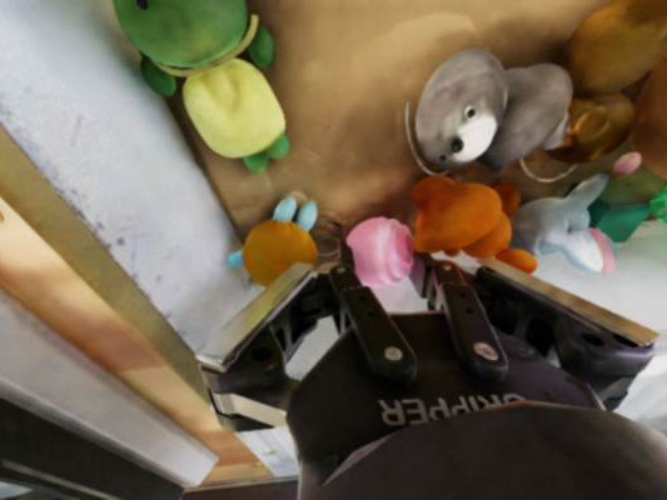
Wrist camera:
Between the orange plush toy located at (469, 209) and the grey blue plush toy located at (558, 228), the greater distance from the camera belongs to the grey blue plush toy.
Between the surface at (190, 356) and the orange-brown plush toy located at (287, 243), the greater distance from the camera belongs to the orange-brown plush toy located at (287, 243).
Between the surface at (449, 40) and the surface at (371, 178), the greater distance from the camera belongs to the surface at (371, 178).
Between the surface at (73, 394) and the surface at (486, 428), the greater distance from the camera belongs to the surface at (73, 394).
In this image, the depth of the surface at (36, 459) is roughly 8.6cm.
